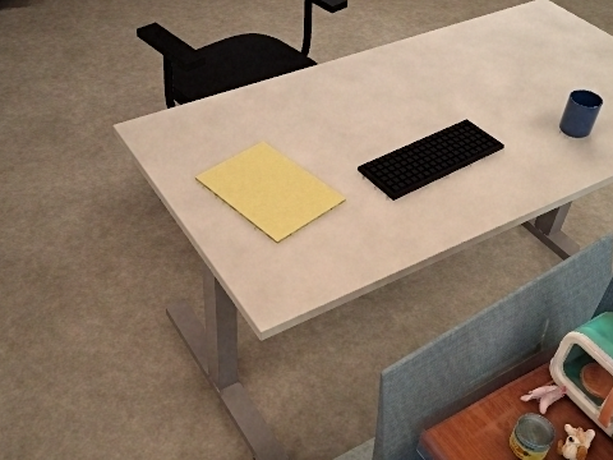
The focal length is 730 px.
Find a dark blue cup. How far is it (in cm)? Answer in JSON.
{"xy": [580, 105], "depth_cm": 177.4}
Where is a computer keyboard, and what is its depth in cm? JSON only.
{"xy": [386, 170], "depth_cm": 169.3}
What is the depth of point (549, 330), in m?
1.453
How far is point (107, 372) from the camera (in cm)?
215.4
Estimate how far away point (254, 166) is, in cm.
171.1
